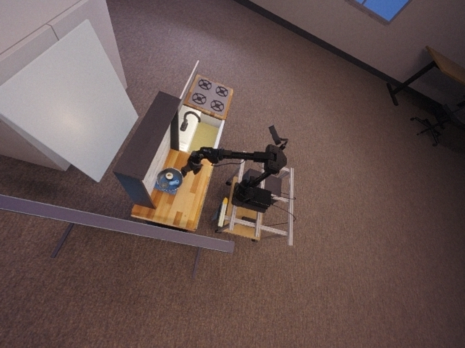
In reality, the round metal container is 11.4 centimeters wide.
